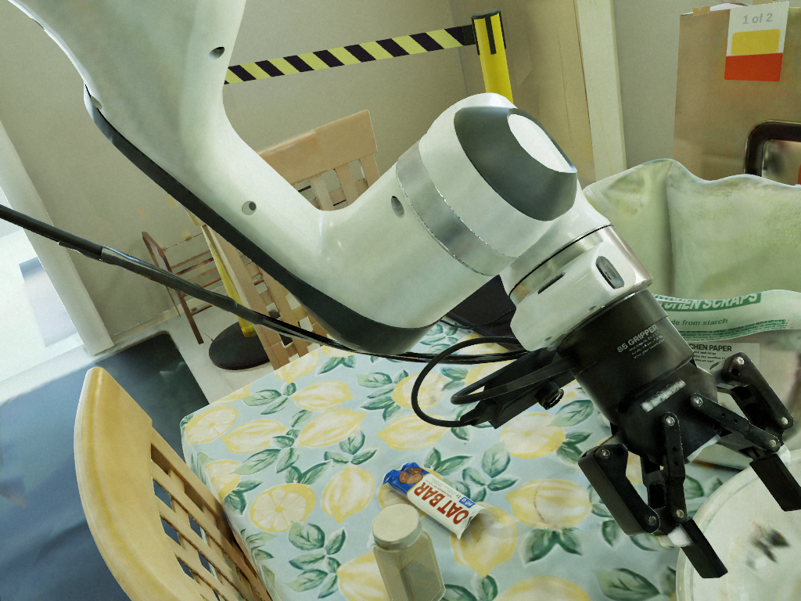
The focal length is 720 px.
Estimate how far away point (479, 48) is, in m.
1.804
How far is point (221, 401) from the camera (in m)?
1.046
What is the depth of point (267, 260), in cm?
42.8
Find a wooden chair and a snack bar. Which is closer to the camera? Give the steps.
Wooden chair: pixel (115, 496), depth ≈ 62.9 cm
Snack bar: pixel (442, 505), depth ≈ 75.7 cm
Comparison: 62.9 < 75.7
Closer: wooden chair
